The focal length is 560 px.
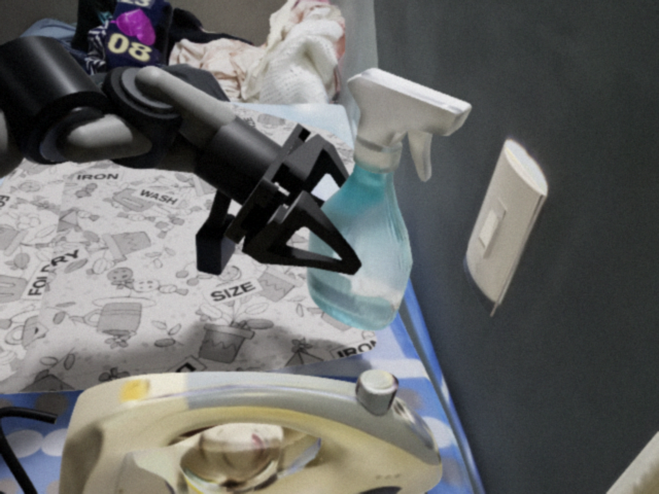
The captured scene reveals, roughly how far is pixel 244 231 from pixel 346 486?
19.1 cm

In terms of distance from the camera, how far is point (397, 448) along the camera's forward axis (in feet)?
1.194

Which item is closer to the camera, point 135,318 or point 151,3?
point 135,318

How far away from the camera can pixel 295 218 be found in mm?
394

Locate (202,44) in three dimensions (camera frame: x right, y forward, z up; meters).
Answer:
(-0.285, 1.248, 0.453)

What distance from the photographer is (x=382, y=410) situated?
0.349 m

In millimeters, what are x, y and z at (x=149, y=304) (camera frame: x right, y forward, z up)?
(-183, 567, -58)

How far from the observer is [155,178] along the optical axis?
754 mm

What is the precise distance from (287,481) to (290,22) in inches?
37.01

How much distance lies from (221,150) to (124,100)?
0.075 metres

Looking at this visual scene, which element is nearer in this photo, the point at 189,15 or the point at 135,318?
the point at 135,318

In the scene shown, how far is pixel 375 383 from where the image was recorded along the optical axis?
34.3cm

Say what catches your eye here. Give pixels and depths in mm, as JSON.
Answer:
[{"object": "turquoise spray bottle", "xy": [375, 302], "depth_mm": 452}, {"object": "black iron power cord", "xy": [21, 475], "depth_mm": 321}, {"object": "white wall light switch", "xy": [514, 208], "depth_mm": 414}]

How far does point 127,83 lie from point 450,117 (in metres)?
0.214

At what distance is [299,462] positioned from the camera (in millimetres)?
365

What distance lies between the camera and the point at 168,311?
56.2cm

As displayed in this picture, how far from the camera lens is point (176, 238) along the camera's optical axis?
0.657 m

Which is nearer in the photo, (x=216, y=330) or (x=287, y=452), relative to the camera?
(x=287, y=452)
